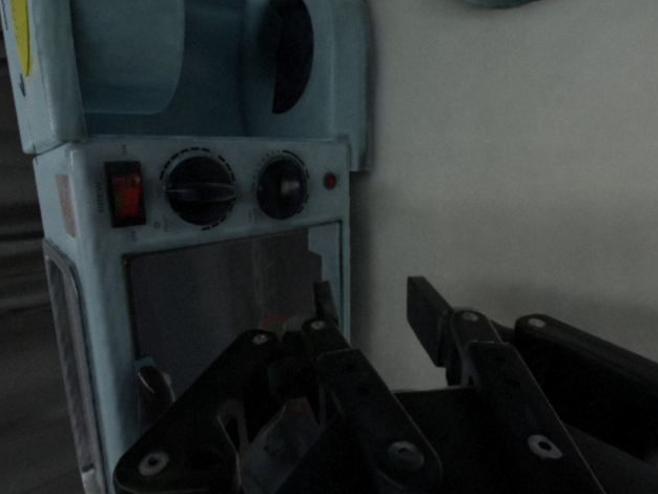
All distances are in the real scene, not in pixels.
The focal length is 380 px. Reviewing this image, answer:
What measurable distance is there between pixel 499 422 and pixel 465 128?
19.9cm

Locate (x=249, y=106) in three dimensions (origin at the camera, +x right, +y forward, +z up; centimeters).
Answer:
(-7.0, 33.0, 12.3)

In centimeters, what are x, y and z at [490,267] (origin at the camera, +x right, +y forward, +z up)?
(9.8, 24.3, -1.2)

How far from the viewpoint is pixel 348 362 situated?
0.096 m

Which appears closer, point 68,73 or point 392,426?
point 392,426

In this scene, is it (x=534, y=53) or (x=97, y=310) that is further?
(x=534, y=53)

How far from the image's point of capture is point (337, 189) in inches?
10.63

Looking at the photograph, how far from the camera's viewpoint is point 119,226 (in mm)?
174

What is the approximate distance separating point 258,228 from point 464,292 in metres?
0.140

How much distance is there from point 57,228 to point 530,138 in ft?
0.935

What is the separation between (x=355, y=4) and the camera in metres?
0.265

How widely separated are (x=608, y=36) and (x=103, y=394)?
0.970 ft

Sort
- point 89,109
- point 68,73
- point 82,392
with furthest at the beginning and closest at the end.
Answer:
point 82,392, point 89,109, point 68,73

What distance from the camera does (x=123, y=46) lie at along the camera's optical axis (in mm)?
176

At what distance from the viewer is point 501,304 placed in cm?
24.1

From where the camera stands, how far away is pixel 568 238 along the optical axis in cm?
21.0

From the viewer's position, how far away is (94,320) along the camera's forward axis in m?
0.177

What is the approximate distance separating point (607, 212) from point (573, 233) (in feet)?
0.057

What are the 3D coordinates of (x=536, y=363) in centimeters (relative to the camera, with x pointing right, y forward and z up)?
(6.1, 11.9, -3.4)

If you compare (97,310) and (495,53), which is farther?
(495,53)

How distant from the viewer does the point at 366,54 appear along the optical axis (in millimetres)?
270

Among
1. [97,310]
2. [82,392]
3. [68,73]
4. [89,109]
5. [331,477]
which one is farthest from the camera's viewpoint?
[82,392]

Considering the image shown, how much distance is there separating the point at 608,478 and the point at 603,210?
0.160 meters
